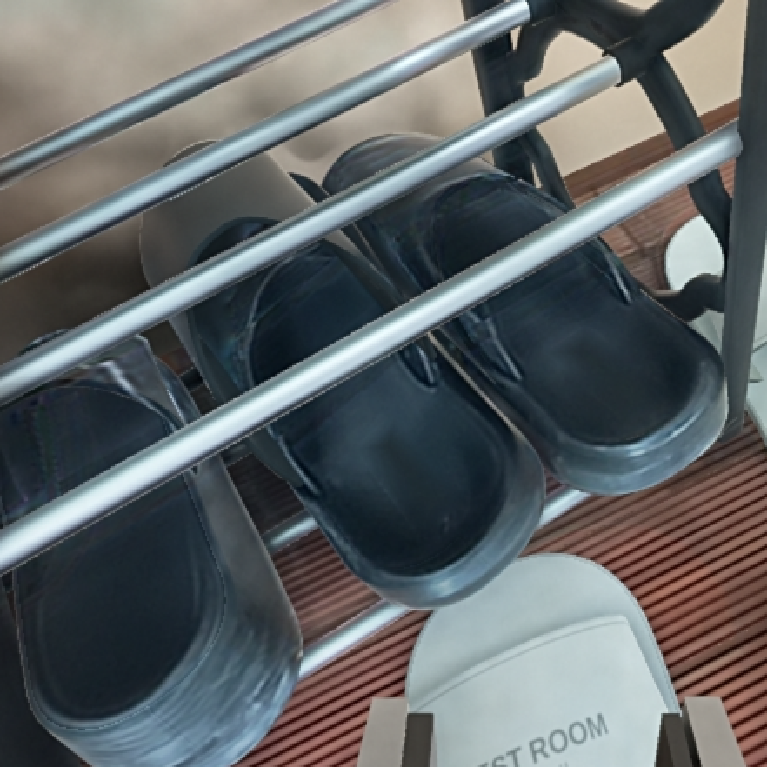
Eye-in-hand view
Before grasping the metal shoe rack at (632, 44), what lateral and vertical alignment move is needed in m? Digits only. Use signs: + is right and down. [0.043, -0.056]
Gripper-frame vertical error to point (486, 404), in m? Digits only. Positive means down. 0.075
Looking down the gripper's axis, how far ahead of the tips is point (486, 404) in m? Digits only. 0.226
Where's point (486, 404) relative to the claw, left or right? left
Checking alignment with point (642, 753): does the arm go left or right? right
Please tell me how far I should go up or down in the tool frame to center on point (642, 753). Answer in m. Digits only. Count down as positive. 0.174
